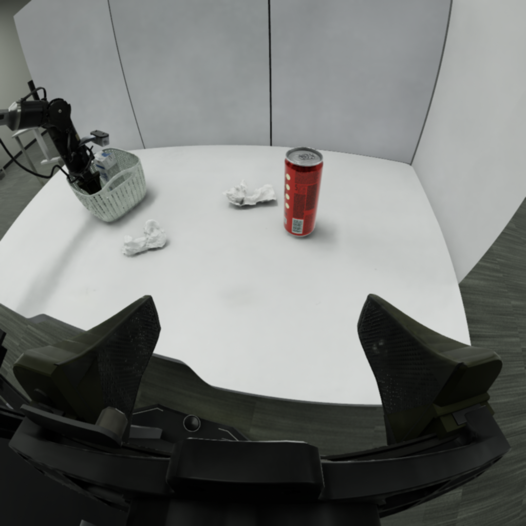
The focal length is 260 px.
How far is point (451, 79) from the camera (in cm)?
33.7
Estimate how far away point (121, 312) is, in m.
0.096
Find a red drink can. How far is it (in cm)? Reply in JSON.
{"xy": [307, 186], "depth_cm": 35.4}
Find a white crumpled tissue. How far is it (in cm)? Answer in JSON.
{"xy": [264, 194], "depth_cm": 49.0}
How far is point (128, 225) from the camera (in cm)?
49.1
